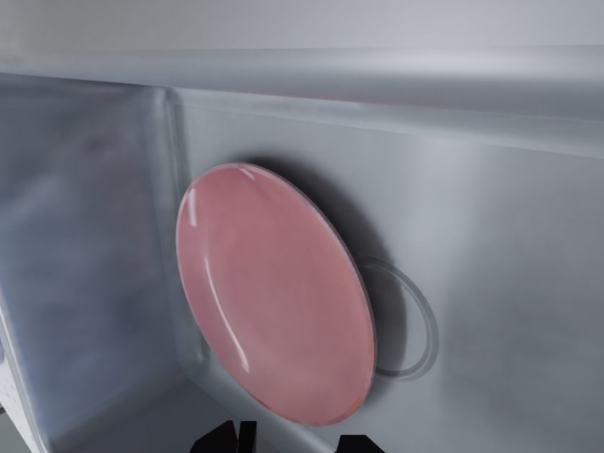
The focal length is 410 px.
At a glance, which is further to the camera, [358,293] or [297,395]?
[297,395]

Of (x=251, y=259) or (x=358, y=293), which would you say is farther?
(x=251, y=259)

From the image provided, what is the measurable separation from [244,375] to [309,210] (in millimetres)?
90

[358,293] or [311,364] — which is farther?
[311,364]

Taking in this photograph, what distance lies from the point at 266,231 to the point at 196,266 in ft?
0.156

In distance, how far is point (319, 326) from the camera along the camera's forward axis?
0.467 feet

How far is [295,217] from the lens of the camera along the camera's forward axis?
13.1cm

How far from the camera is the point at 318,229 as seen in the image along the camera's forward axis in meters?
0.123

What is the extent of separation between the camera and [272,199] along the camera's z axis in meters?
0.135

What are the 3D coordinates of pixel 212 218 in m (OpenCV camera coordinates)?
(-0.035, -0.003, 0.162)

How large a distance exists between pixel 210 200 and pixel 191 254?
3.1cm

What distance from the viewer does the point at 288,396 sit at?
0.160 m

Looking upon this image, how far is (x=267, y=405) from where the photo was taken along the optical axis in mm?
165

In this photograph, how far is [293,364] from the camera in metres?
0.158

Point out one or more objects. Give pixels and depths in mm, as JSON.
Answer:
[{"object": "pink plate", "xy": [278, 316], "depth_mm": 156}]

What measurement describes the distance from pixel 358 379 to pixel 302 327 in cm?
2.9

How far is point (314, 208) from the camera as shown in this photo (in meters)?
0.116

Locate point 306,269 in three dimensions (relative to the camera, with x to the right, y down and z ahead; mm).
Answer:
(1, 14, 138)
